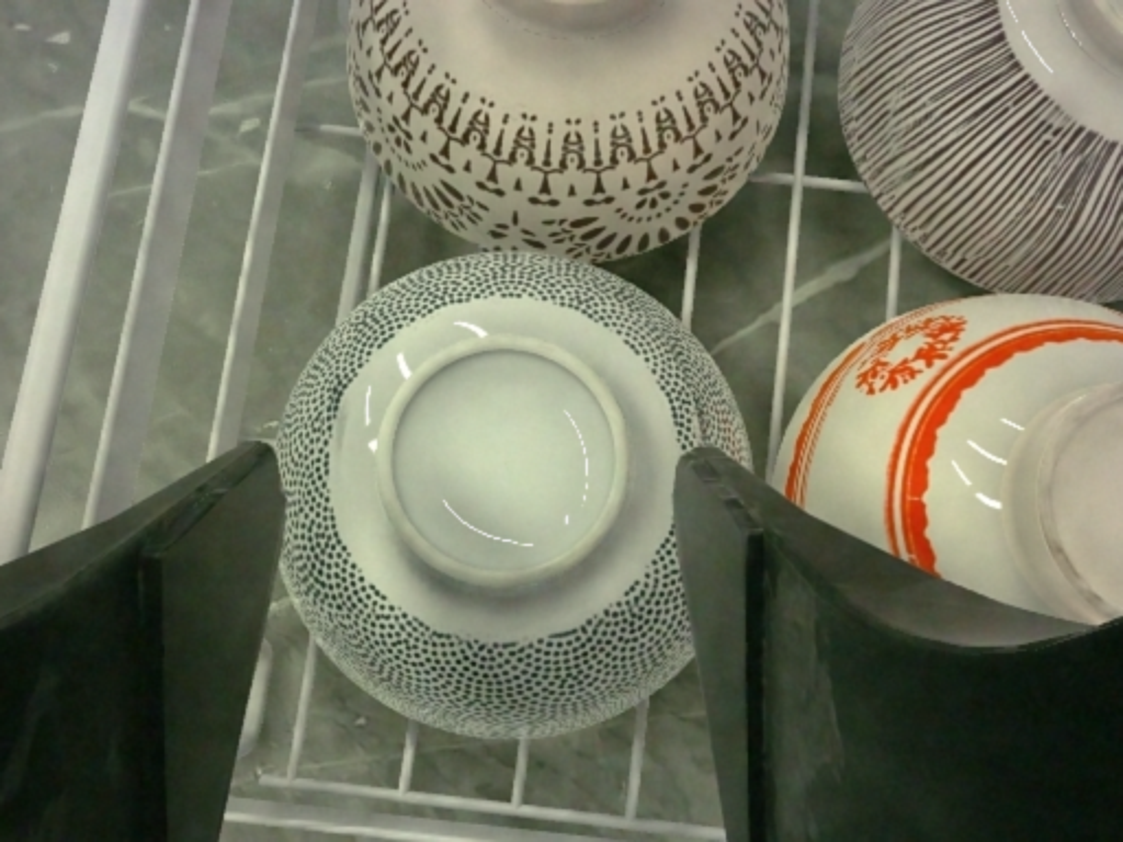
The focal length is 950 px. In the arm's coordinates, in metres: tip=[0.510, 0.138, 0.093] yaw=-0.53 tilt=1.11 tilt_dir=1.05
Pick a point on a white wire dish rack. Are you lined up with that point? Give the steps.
White wire dish rack: at (88, 213)
Spot straight below the gripper: (493, 467)
Offset right in the picture ≈ -0.059 m
Offset up in the picture ≈ 0.033 m
Picture right, in the arm's axes = (cos(yaw), sin(yaw)) = (cos(-0.53), sin(-0.53)) = (0.863, -0.506)
Picture up, in the arm's axes = (-sin(yaw), cos(yaw)) = (0.506, 0.863)
Move = offset right × picture right + offset up × picture up = -0.059 × (0.863, -0.506) + 0.033 × (0.506, 0.863) = (-0.034, 0.058) m
Goal = tip + move = (0.510, 0.138) + (-0.034, 0.058) = (0.476, 0.196) m
Length of the move = √((-0.034)² + 0.058²) = 0.067 m
Lined up (within 0.02 m)? 0.067 ≥ 0.02, so no
